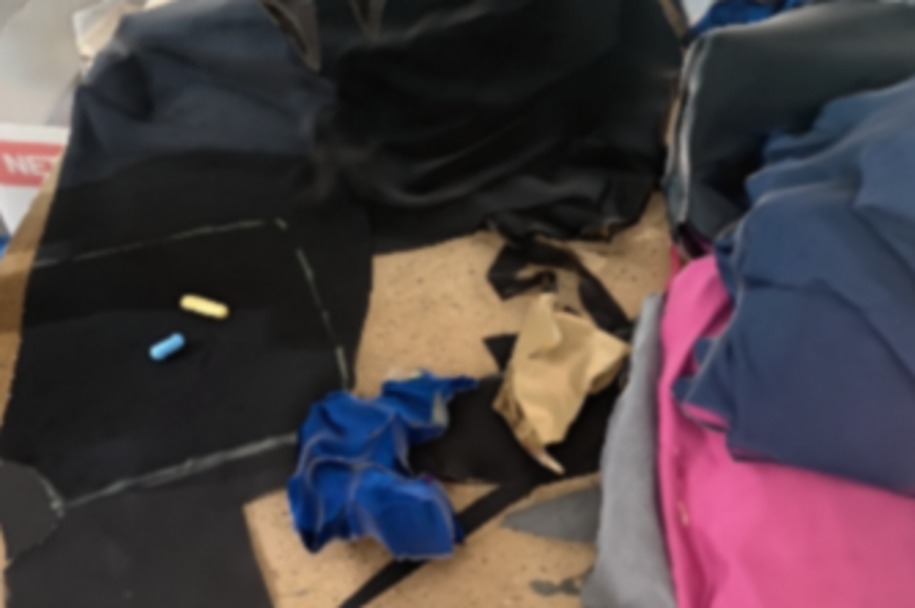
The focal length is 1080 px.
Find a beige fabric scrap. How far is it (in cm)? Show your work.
Pixel: (549, 340)
Opposite edges: (517, 436), (586, 320)
Span in the image = sqrt((586 - 517)^2 + (436 - 320)^2) = 135 px
Actual span ≈ 10.5 cm
Depth = focal length * actual span / span in the image = 1080 * 10.5 / 135 = 84.0 cm
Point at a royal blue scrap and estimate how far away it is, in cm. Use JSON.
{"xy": [368, 486], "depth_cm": 70.4}
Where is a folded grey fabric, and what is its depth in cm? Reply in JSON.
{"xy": [647, 538], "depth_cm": 68.4}
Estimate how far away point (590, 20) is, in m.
1.051
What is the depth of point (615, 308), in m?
0.915
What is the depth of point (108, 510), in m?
0.768
